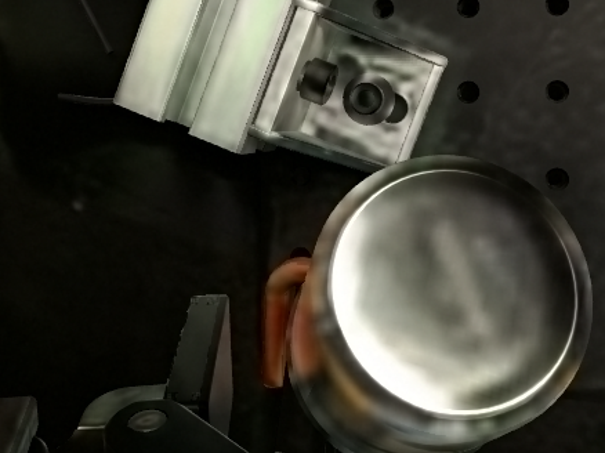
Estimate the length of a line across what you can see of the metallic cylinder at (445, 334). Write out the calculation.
Physical span ≈ 5.0 cm
Endpoints: (360, 182), (501, 434)
Span in pixels = √((501 - 360)² + (434 - 182)²) = 289 px
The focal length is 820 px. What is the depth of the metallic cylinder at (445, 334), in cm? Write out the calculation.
Depth = focal length · physical span / span in pixels = 820 · 5.0 / 289 = 14.2 cm
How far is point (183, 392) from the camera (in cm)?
12.0
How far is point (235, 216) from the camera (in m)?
0.271
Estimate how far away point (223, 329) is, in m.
0.141
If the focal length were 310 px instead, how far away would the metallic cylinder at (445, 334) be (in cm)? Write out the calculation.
Depth = focal length · physical span / span in pixels = 310 · 5.0 / 289 = 5.4 cm
